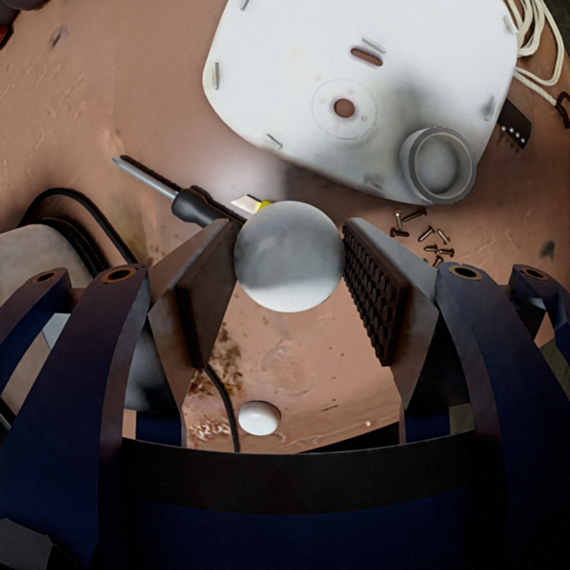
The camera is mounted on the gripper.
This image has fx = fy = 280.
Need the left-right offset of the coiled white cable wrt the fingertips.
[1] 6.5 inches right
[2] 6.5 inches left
1
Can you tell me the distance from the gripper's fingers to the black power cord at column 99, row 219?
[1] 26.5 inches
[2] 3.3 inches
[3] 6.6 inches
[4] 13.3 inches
3
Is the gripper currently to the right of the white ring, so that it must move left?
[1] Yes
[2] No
2
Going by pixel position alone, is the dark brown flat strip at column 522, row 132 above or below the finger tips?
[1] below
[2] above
2
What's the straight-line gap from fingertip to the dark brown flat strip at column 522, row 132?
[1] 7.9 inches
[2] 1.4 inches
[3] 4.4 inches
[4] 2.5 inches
1
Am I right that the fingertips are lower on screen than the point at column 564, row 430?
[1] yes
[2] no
2
